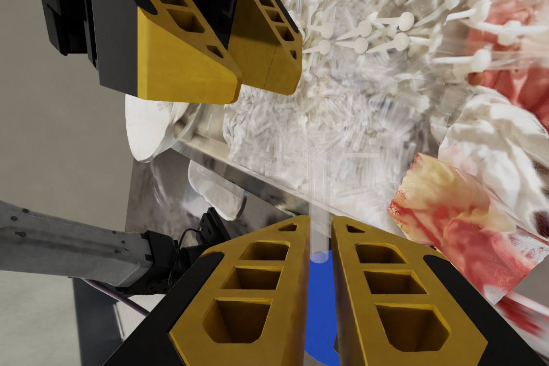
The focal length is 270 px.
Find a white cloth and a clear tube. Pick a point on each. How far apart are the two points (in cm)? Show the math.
White cloth: at (524, 177), depth ≈ 17.4 cm
Clear tube: at (315, 168), depth ≈ 8.1 cm
Offset in the image plane ≈ 13.7 cm
Depth offset = 17.4 − 8.1 = 9.3 cm
Straight-line distance = √(offset in the image plane² + depth offset²) = √(13.7² + 9.3²) = 16.6 cm
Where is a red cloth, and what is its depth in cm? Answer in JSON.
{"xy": [543, 54], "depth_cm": 19.1}
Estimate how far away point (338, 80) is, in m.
0.324
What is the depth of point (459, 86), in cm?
23.4
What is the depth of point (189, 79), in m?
0.108
